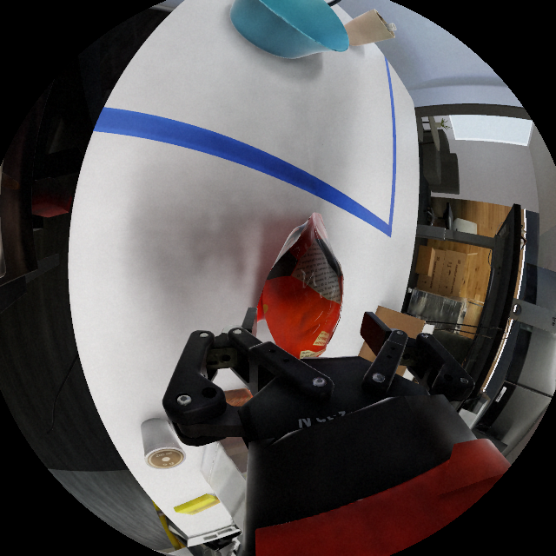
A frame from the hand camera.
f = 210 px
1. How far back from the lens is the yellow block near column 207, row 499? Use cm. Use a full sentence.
The yellow block near column 207, row 499 appears at a camera distance of 22.4 cm.
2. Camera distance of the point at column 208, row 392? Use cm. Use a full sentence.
The z-distance from the camera to the point at column 208, row 392 is 6.8 cm.
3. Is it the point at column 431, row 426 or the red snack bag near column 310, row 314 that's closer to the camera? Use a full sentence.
In this photo, of the point at column 431, row 426 and the red snack bag near column 310, row 314, the one closer to the camera is the point at column 431, row 426.
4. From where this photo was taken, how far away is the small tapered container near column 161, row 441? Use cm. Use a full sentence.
Along the camera's viewing axis, the small tapered container near column 161, row 441 is 13.5 cm out.
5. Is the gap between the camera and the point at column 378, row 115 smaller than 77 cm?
Yep.
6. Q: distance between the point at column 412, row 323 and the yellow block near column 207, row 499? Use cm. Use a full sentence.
The point at column 412, row 323 and the yellow block near column 207, row 499 are 57.4 cm apart.
